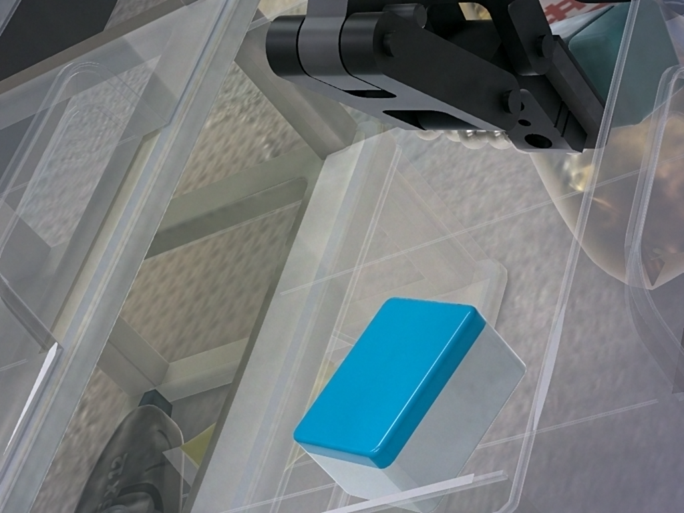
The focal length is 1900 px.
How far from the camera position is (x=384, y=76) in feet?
1.153

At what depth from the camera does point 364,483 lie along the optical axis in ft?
1.352

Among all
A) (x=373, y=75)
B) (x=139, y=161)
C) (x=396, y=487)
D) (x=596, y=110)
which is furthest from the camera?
(x=139, y=161)

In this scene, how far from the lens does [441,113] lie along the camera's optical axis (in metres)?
0.394

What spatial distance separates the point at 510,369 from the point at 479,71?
0.071m

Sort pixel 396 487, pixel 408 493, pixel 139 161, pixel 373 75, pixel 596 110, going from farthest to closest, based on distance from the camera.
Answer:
pixel 139 161 > pixel 596 110 > pixel 396 487 > pixel 373 75 > pixel 408 493

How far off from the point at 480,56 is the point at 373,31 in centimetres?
5.5

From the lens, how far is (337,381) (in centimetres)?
42.0

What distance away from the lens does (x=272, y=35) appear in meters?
0.359

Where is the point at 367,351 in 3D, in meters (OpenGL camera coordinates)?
(0.006, -0.021, -0.421)

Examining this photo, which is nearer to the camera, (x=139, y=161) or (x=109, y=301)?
(x=109, y=301)

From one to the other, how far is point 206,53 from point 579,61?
0.103 m

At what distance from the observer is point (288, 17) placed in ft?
1.181

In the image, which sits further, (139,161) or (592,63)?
(139,161)

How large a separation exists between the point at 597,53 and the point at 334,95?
8.8cm

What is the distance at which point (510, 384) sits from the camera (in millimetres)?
414

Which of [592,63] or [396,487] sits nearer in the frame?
[396,487]

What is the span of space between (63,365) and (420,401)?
0.266 feet

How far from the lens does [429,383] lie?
0.400 metres

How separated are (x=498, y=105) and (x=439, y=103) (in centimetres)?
2.1

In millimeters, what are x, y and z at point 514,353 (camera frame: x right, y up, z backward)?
(38, -21, -415)

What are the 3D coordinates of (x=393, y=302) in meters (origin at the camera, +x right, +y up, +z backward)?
(0.012, -0.010, -0.428)

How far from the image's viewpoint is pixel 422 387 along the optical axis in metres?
0.399
